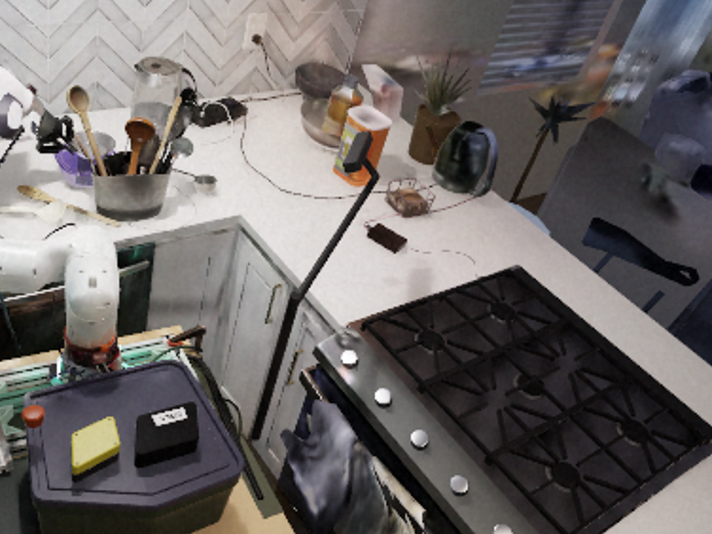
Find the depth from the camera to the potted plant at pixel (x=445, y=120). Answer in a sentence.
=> The picture puts the potted plant at pixel (x=445, y=120) at a depth of 8.9 feet.
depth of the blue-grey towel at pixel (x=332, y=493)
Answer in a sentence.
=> The range from the camera to the blue-grey towel at pixel (x=332, y=493) is 6.4 feet.
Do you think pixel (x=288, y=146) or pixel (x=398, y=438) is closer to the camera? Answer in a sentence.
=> Of pixel (x=288, y=146) and pixel (x=398, y=438), the shallower in depth is pixel (x=398, y=438).
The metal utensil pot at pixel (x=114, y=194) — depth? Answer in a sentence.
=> From the lens, the metal utensil pot at pixel (x=114, y=194) is about 6.6 feet away.
